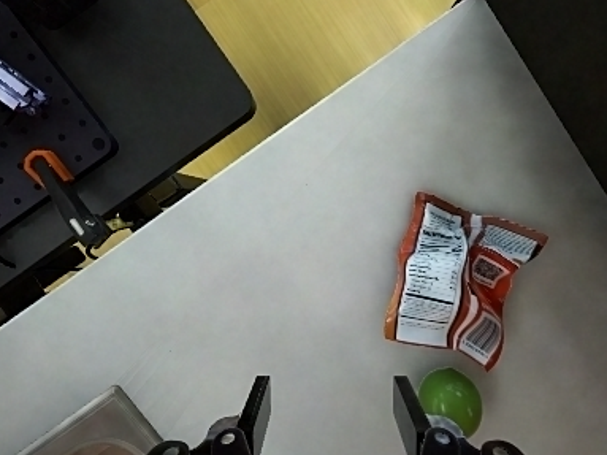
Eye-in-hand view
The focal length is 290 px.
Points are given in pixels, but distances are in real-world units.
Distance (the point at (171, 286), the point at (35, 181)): 178 mm
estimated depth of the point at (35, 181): 319 mm
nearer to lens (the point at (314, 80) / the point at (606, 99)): The point at (606, 99)
